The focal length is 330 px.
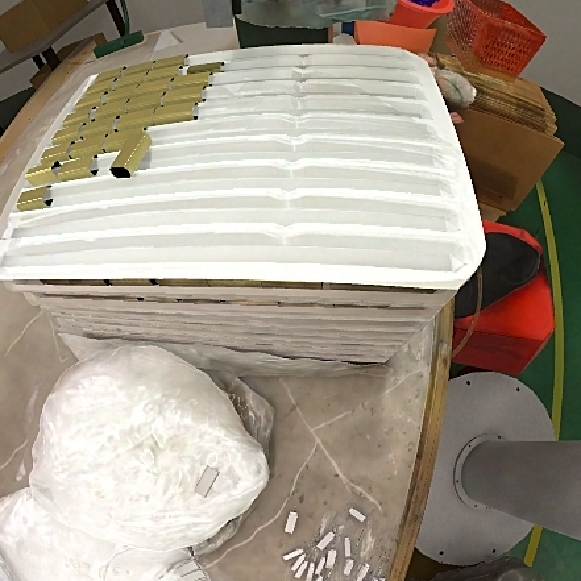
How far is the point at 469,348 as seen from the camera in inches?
23.51

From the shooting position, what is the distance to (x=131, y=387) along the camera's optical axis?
0.971ft

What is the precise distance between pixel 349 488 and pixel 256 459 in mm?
131

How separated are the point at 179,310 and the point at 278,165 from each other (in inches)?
5.53

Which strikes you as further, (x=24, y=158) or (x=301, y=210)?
(x=24, y=158)

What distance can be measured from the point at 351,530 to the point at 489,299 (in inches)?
19.54

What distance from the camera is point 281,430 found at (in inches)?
14.89

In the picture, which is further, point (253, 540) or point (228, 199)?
point (253, 540)

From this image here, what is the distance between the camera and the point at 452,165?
209 millimetres

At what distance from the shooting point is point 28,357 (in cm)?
43.4

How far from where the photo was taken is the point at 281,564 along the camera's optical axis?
307 millimetres

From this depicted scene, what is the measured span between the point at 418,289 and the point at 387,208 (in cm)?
5.6

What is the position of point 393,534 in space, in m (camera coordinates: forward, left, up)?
(0.316, -0.132, -0.294)

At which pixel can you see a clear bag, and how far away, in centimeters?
(204, 352), 37.5 centimeters

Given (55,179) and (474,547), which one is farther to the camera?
(474,547)

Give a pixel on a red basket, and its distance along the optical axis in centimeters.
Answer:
[497, 33], 50.8 centimeters

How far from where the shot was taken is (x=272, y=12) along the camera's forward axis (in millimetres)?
298

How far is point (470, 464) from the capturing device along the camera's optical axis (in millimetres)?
598

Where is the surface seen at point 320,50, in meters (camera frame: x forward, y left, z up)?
(0.299, -0.034, 0.264)
